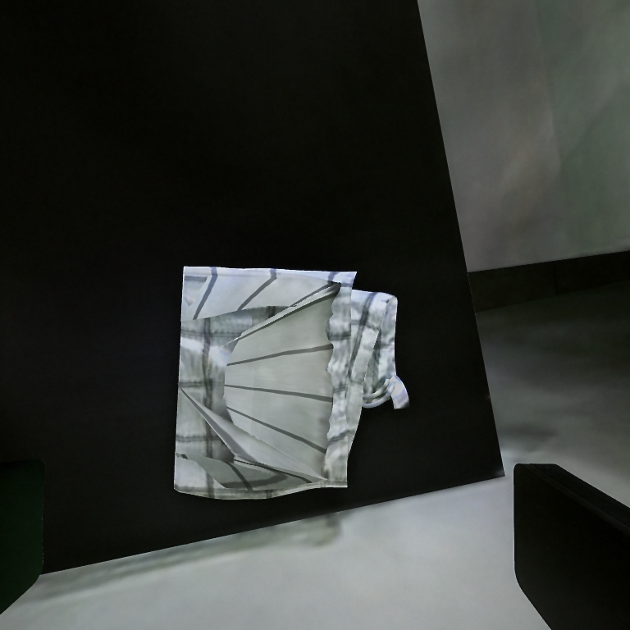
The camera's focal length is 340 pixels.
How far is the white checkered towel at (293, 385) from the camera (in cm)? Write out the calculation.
Actual span ≈ 14.8 cm
Edge pixels: (178, 381), (405, 390)
Span in the image = √((405 − 178)² + (390 − 381)²) = 227 px
Distance from the camera = focal length × actual span / span in the image = 340 × 14.8 / 227 = 22.2 cm
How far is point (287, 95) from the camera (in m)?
0.219
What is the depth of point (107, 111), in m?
0.218
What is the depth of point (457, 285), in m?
0.228
